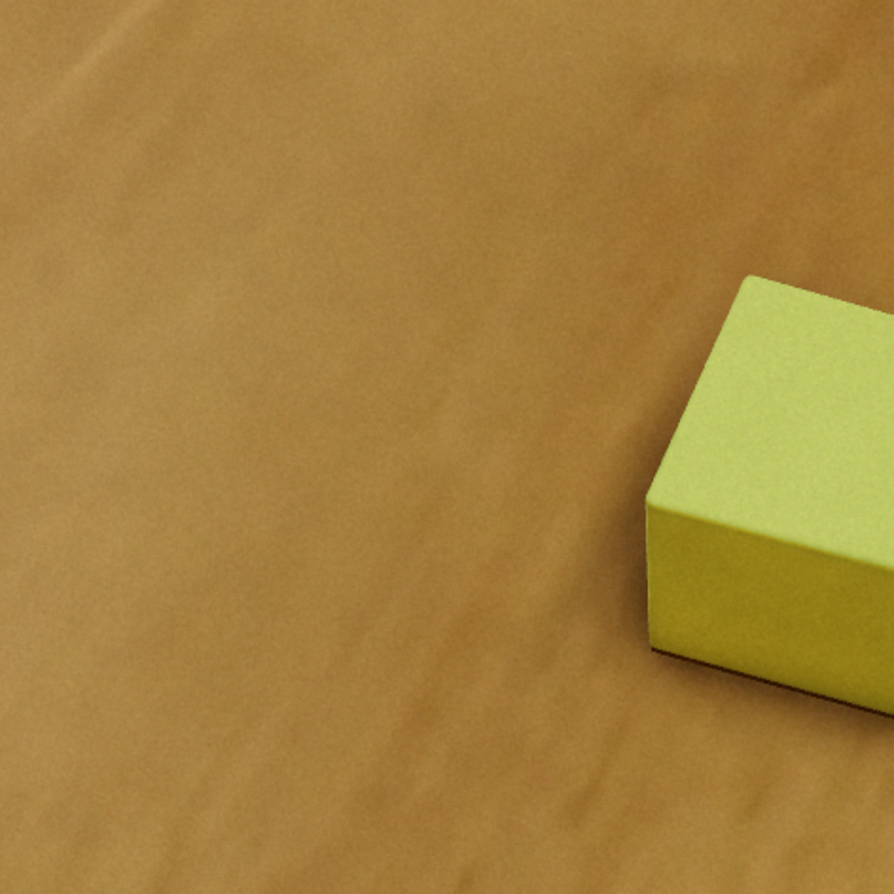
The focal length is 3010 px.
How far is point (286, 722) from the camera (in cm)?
32.6
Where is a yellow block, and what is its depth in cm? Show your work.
Pixel: (779, 538)
Edge pixels: (783, 687), (889, 314)
Apparent span = √((889 − 783)² + (687 − 314)²) = 388 px
Physical span ≈ 4.1 cm
Distance from the camera = focal length × physical span ÷ apparent span = 3010 × 4.1 ÷ 388 = 31.8 cm
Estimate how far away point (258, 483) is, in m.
0.343
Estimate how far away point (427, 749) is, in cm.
32.3
